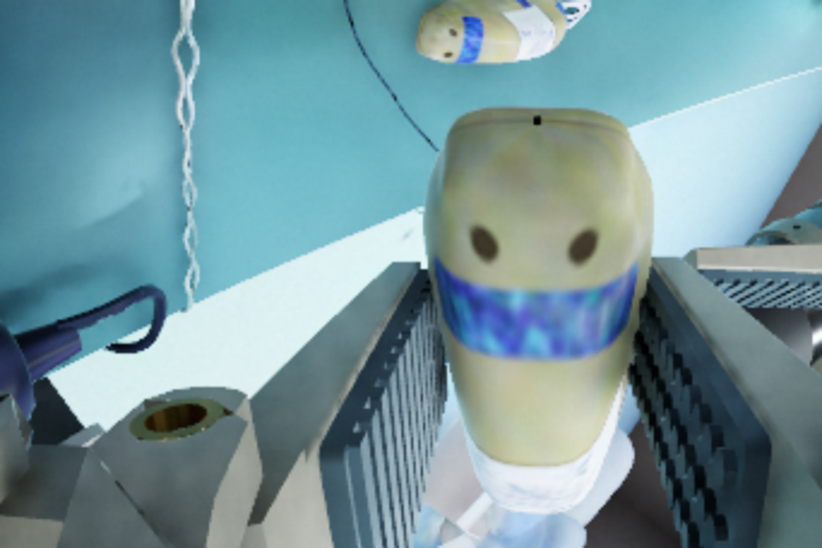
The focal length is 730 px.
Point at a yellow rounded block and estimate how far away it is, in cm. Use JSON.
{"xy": [505, 195], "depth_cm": 7.6}
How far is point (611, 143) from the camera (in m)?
0.076
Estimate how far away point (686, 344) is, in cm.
6.8
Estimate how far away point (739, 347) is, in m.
0.064
